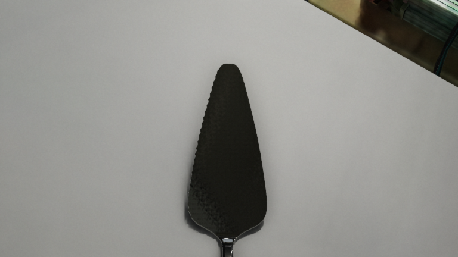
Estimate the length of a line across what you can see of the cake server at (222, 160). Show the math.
Physical size ≈ 4.1 cm
Endpoints: (193, 160), (261, 160)
Size in the image = 261 - 193 = 68 px
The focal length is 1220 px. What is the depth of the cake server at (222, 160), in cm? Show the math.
Depth = focal length · physical size / size in the image = 1220 · 4.1 / 68 = 73.6 cm
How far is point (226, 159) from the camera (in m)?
0.735
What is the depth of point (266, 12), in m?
0.815
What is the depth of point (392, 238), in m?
0.728
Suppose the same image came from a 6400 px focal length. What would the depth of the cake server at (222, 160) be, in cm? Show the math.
Depth = focal length · physical size / size in the image = 6400 · 4.1 / 68 = 385.9 cm
